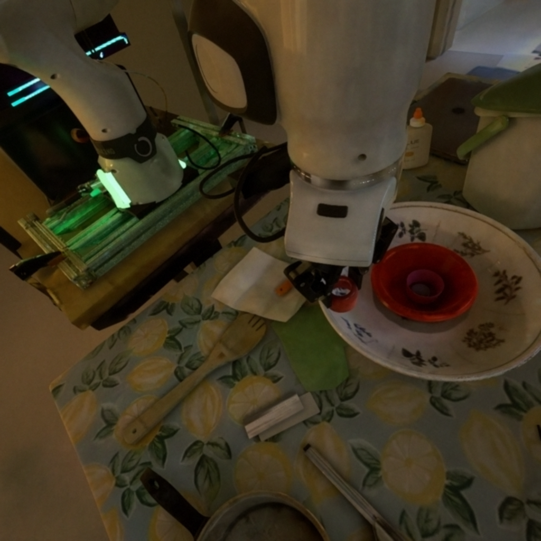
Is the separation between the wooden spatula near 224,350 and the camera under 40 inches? yep
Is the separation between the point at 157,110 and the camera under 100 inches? yep
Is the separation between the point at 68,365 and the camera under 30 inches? nope
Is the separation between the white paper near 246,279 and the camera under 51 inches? yep
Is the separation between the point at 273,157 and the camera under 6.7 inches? nope
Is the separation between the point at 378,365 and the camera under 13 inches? nope
